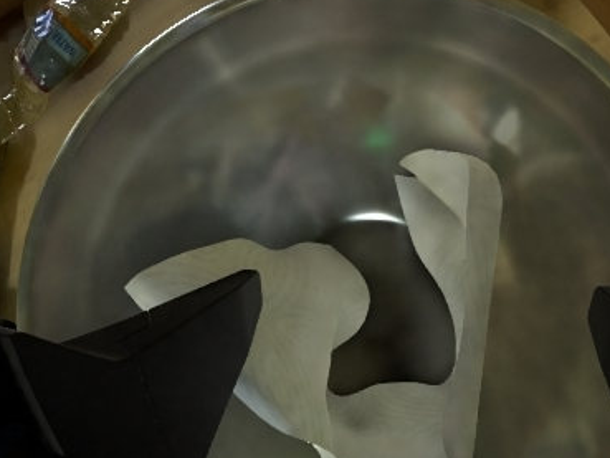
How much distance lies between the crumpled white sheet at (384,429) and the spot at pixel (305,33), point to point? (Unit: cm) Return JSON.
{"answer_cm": 16.0}
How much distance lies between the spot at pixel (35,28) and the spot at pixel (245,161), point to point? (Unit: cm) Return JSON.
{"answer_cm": 19.3}
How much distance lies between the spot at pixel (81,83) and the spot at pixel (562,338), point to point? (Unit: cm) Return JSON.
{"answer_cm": 33.5}
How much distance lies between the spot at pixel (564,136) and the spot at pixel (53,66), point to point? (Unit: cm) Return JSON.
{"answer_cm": 28.3}
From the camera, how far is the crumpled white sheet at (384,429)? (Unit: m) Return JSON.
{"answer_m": 0.176}
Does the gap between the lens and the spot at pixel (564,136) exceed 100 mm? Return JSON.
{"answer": true}
